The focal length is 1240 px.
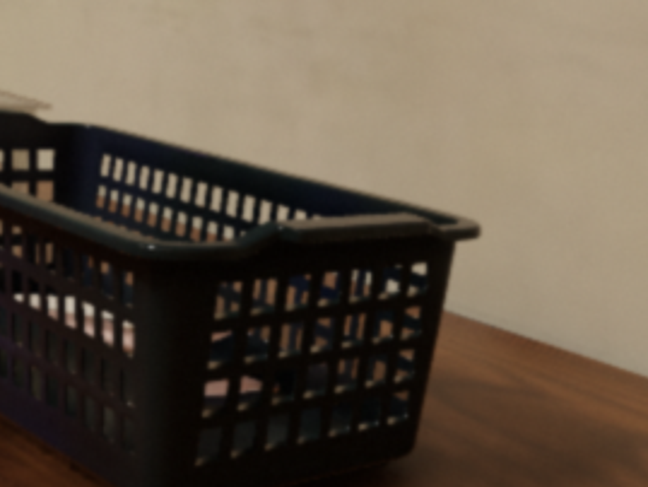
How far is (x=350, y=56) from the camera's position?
0.73m

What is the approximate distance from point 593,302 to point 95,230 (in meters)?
0.29

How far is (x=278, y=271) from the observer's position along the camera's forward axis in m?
0.38

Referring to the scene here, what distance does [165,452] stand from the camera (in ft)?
1.25

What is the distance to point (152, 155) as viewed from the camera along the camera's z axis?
59.2 centimetres

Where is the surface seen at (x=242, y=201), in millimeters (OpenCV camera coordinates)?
(-33, -18, 535)

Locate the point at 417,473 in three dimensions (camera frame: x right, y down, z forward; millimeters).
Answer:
(33, 79, 439)

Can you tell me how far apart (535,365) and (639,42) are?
0.16 m

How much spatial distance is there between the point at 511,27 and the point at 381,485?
0.940 ft

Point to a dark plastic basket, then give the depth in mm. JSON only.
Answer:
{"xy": [184, 452], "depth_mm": 381}

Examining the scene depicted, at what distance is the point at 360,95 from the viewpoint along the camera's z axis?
2.387ft

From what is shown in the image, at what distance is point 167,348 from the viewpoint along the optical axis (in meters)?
0.37

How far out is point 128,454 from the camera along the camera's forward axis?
0.39 m

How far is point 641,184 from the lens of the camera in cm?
56.6
